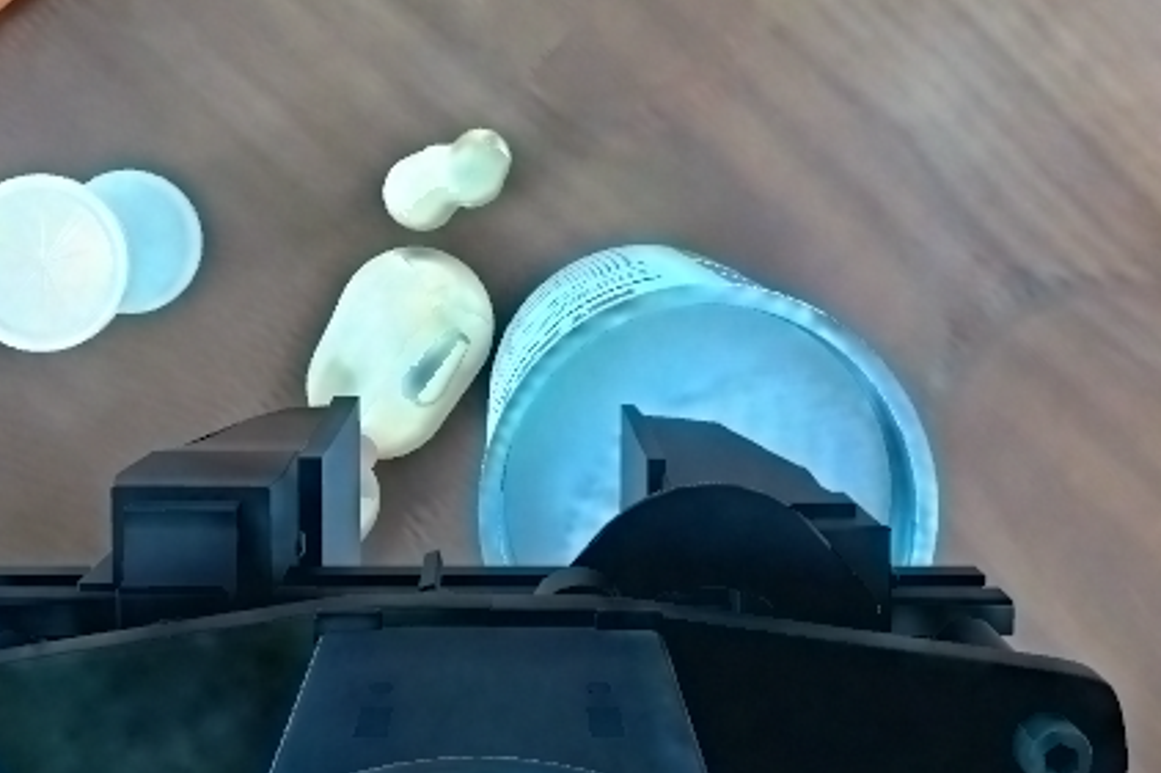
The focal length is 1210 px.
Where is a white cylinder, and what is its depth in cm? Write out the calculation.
Location: (28, 292)
Opposite edges: (73, 178), (79, 343)
Span in the image = √((79 − 73)² + (343 − 178)²) = 165 px
Real span ≈ 2.7 cm
Depth = focal length × real span / span in the image = 1210 × 2.7 / 165 = 19.8 cm
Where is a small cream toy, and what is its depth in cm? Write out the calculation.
Location: (444, 317)
Opposite edges: (322, 340), (442, 422)
Span in the image = √((442 − 322)² + (422 − 340)²) = 145 px
Real span ≈ 2.8 cm
Depth = focal length × real span / span in the image = 1210 × 2.8 / 145 = 23.4 cm
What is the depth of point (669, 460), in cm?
13.1
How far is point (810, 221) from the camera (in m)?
0.248
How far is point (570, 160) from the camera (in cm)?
24.7
